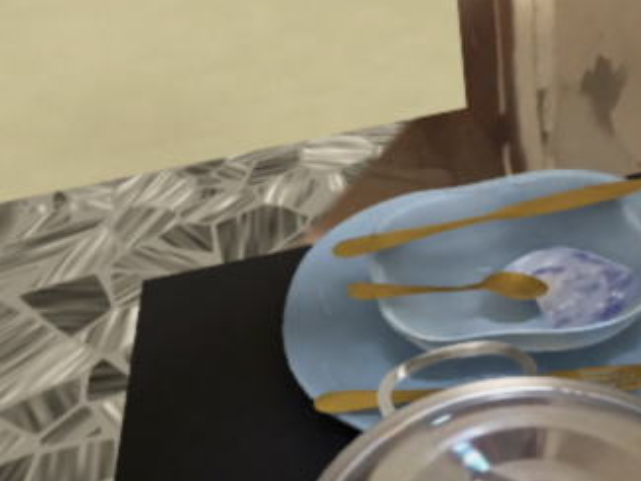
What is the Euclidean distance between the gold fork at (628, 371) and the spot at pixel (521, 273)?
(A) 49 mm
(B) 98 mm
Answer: B
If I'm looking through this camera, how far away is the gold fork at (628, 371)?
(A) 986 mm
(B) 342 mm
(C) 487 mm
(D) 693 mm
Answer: B
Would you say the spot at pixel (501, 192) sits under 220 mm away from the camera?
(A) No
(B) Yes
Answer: A
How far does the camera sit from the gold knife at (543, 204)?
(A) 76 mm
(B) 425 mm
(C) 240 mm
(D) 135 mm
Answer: B
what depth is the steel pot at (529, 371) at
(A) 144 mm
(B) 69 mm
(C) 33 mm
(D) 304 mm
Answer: D
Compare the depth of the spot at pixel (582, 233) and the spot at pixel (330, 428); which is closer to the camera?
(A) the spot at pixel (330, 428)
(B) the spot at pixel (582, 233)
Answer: A
